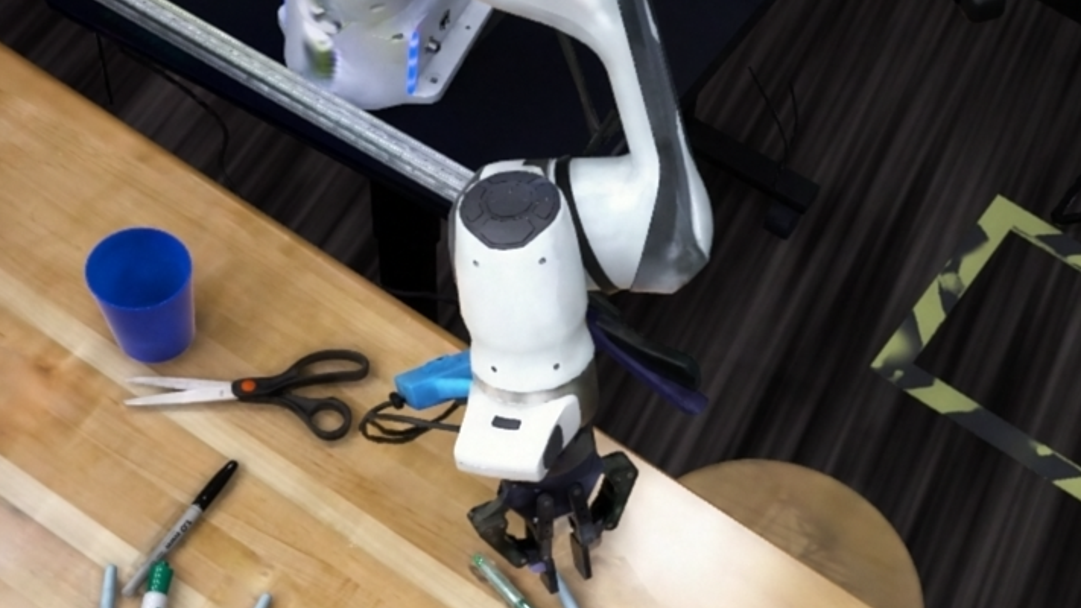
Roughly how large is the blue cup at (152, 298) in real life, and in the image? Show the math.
Actual size: about 11.3 cm
Endpoints: (119, 231), (180, 354)
Apparent size = sqrt((180 - 119)^2 + (354 - 231)^2) = 137 px
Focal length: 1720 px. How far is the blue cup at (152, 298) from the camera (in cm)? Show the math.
Depth = focal length * actual size / apparent size = 1720 * 11.3 / 137 = 141.9 cm
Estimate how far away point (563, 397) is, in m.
1.20
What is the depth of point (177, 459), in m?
1.40
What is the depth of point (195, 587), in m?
1.35
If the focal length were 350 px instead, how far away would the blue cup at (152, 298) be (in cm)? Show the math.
Depth = focal length * actual size / apparent size = 350 * 11.3 / 137 = 28.9 cm
